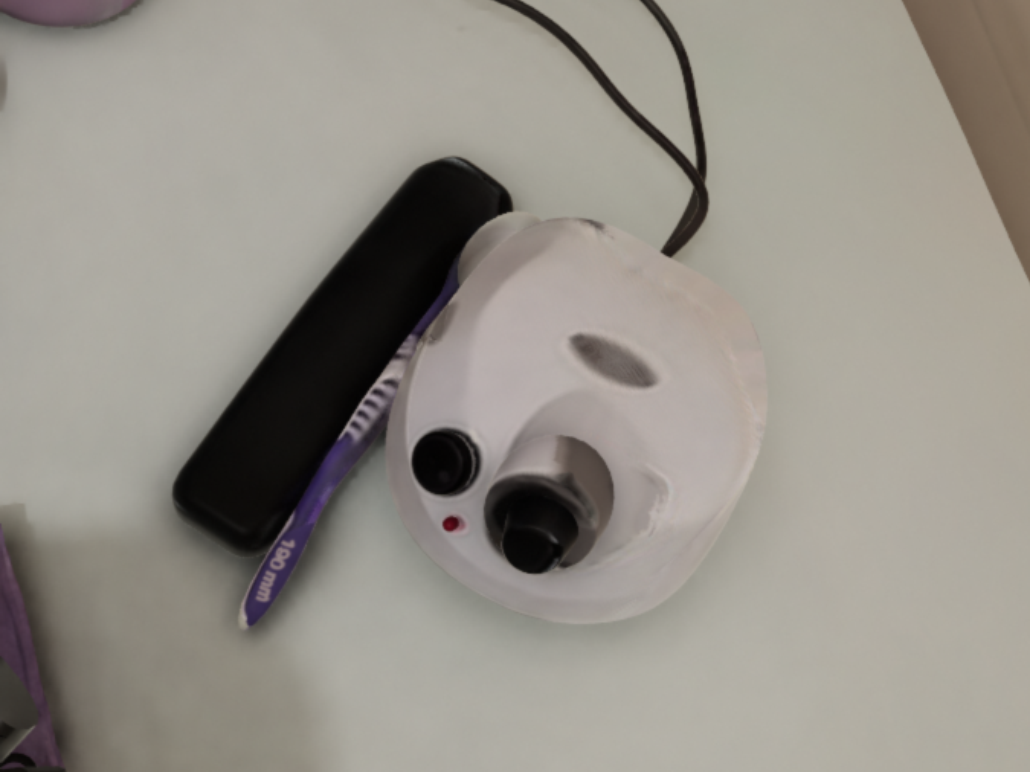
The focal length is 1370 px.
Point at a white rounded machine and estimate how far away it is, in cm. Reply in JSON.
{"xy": [598, 505], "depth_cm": 46.1}
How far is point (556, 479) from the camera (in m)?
0.453
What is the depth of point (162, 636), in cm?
49.9
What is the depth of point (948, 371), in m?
0.618
